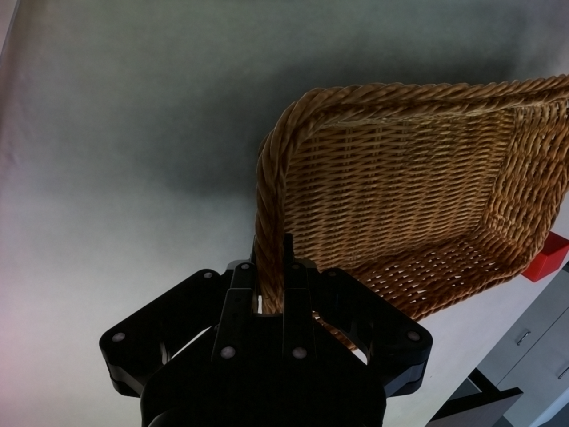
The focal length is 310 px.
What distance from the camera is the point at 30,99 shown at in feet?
0.482

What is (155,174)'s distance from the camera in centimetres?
19.0

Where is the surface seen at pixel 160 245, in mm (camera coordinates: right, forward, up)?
(-85, 216, -22)

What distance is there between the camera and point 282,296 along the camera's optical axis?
0.175 m

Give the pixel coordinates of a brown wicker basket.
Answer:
(324, 108)

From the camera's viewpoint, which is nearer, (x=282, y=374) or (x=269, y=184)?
(x=282, y=374)

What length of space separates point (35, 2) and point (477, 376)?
1.606m

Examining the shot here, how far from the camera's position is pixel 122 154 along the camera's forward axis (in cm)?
17.7

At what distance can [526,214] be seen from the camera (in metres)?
0.306

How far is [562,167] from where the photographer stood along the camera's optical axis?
0.273m

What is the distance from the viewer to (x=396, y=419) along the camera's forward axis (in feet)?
2.027

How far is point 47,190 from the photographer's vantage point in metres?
0.170

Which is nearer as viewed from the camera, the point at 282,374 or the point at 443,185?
the point at 282,374

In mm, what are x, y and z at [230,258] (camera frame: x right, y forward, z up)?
(-42, 247, -35)

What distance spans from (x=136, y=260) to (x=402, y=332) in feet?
0.568

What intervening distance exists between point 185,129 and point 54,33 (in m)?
0.070

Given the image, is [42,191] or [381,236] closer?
[42,191]

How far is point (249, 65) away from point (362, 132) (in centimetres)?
8.5
